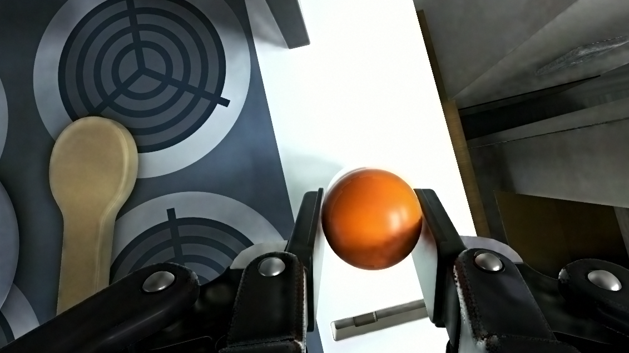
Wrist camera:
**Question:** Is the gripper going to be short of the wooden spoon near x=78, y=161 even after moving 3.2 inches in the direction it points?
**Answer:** no

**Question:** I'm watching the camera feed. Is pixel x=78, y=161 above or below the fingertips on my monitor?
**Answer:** above

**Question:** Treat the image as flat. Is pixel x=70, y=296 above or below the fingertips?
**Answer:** below

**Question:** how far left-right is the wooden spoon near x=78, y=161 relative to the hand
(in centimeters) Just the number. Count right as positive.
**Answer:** -14.2

